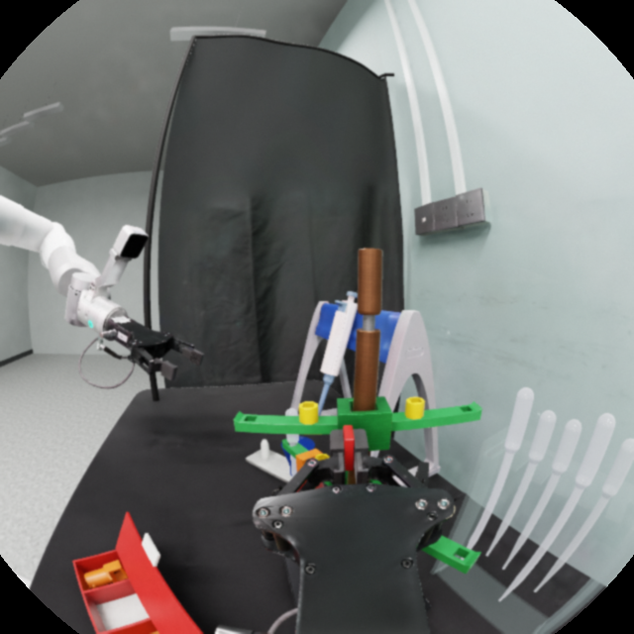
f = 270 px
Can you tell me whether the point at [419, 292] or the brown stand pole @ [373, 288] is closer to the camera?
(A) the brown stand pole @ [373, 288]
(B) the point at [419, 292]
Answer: A
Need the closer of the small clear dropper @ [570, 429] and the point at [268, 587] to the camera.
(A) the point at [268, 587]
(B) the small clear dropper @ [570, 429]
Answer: B
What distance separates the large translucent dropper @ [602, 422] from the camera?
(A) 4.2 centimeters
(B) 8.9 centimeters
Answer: B
